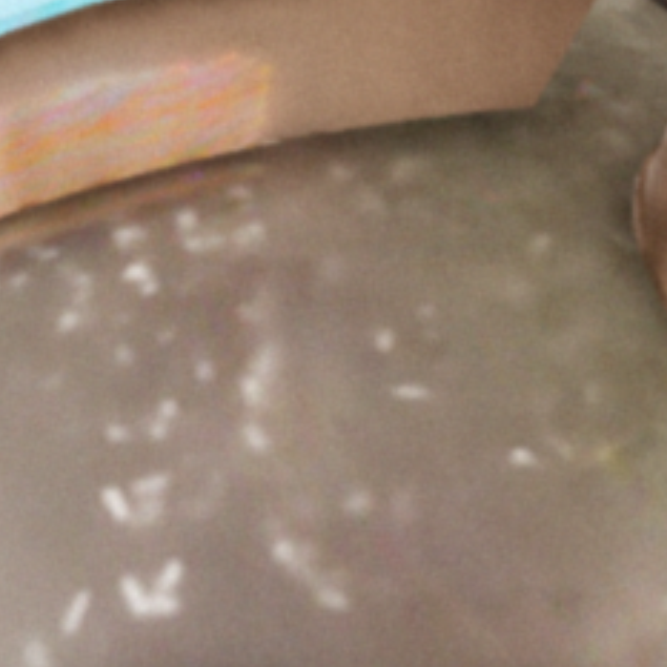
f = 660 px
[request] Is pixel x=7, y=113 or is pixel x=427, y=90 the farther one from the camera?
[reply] pixel x=427, y=90
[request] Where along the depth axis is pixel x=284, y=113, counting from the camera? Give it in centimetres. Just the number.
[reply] 13.5
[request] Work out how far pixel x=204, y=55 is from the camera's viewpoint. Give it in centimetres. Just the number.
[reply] 11.9
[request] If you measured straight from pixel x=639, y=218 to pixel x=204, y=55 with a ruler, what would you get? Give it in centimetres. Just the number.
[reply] 9.4
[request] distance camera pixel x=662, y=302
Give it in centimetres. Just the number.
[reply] 12.3
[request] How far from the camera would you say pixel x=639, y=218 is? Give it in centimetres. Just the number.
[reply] 13.1
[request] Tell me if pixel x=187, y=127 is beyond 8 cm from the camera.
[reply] yes
